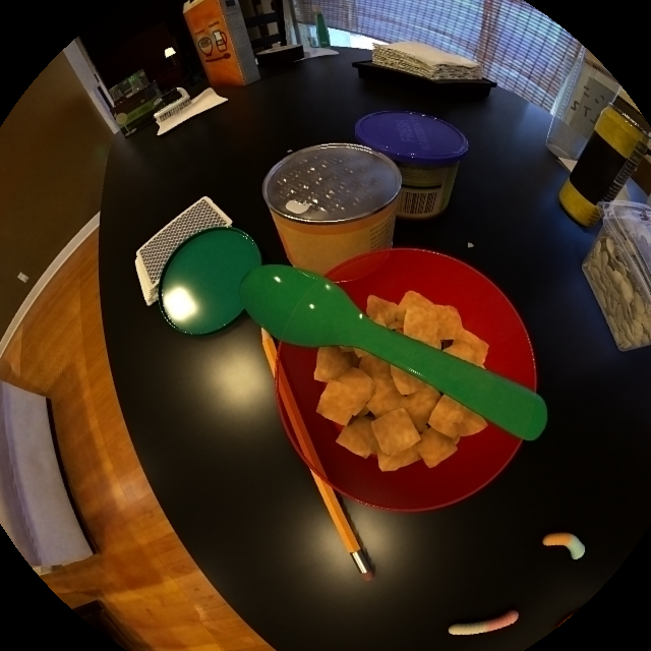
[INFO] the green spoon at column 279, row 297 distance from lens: 119 millimetres
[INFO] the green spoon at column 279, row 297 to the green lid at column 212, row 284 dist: 91 millimetres
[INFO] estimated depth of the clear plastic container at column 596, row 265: 138 millimetres
